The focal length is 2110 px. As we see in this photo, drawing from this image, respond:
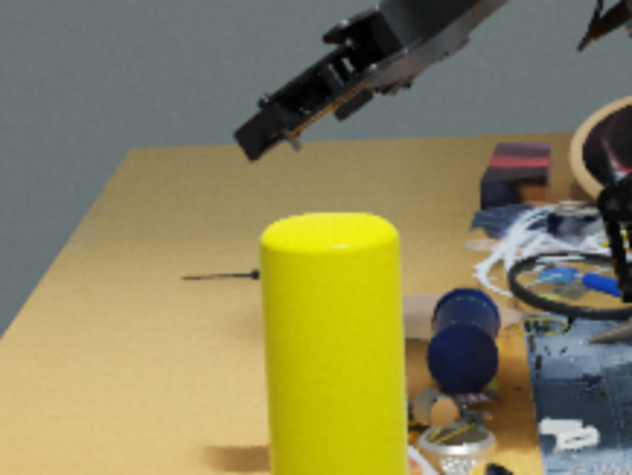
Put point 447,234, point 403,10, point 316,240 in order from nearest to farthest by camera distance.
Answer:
point 316,240
point 403,10
point 447,234

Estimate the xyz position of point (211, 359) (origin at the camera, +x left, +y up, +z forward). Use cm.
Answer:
(5.9, -6.9, 119.4)

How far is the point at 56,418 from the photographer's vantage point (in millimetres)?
1109

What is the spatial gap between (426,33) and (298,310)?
16.9cm

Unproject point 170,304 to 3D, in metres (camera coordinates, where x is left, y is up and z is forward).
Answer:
(0.090, -0.041, 1.310)

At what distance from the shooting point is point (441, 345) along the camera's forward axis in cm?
110.8

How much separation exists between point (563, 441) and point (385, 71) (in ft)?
0.76

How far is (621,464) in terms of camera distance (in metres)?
0.99

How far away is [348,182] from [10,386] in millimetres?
507

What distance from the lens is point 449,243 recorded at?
1422 millimetres

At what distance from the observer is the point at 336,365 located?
759mm

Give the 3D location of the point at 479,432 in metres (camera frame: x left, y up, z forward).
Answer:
(-0.079, -0.095, 1.026)

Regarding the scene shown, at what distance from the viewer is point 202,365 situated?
1185 mm

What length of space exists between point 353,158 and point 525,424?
25.97 inches

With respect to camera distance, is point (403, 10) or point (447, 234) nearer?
point (403, 10)

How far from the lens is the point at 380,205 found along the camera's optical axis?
1.54 m

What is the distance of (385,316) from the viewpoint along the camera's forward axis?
76.4cm

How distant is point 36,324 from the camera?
4.201ft

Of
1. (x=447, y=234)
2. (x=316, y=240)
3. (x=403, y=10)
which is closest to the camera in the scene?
(x=316, y=240)

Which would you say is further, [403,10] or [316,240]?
[403,10]

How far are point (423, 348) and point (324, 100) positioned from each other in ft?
1.10

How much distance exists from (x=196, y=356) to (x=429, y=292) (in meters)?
0.18
